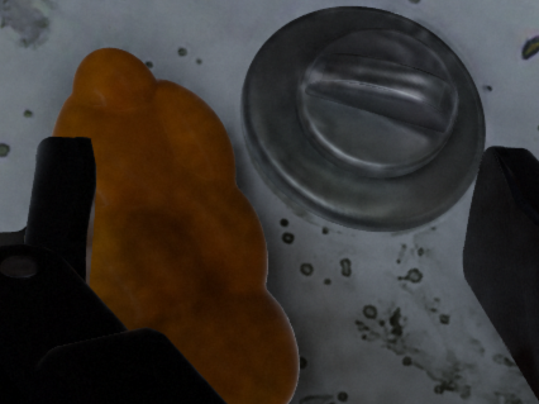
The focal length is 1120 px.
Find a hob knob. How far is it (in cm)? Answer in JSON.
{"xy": [405, 122], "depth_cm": 23.5}
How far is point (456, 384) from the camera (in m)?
0.23
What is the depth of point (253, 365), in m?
0.20
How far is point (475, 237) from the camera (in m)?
0.17
